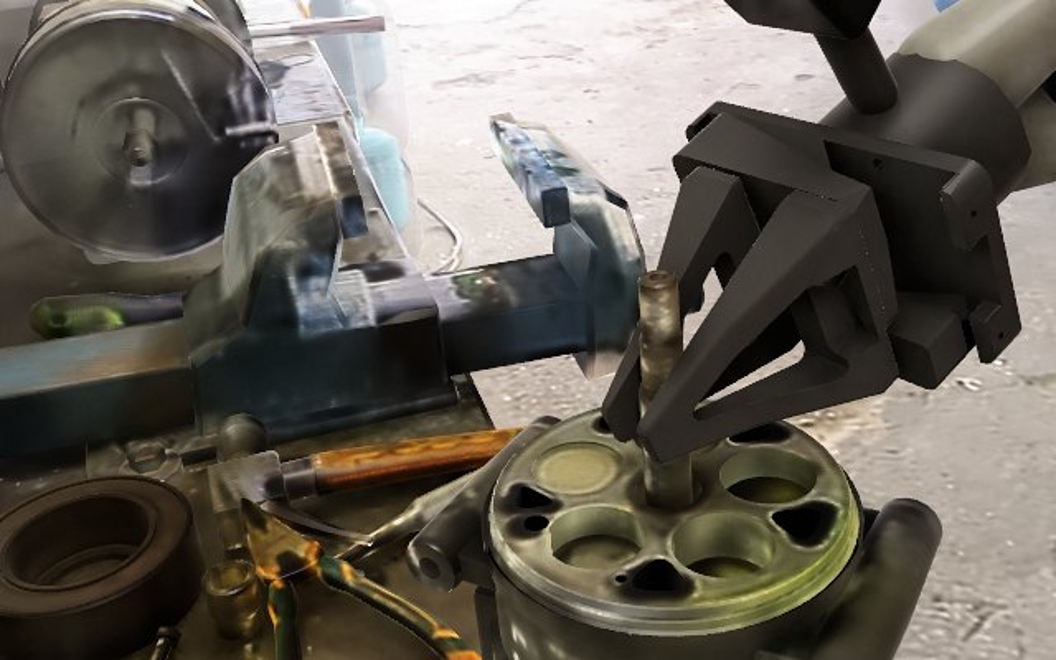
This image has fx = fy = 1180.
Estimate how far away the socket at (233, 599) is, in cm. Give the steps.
Actual span ~ 3.5 cm
Opposite edges: (224, 561), (243, 638)
Span in pixels = sqrt((243 - 224)**2 + (638 - 561)**2) = 79 px
Depth = focal length * actual span / span in pixels = 1180 * 3.5 / 79 = 52.3 cm
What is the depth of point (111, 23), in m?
0.746
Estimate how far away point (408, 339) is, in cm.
66.7
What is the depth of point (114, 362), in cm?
65.5
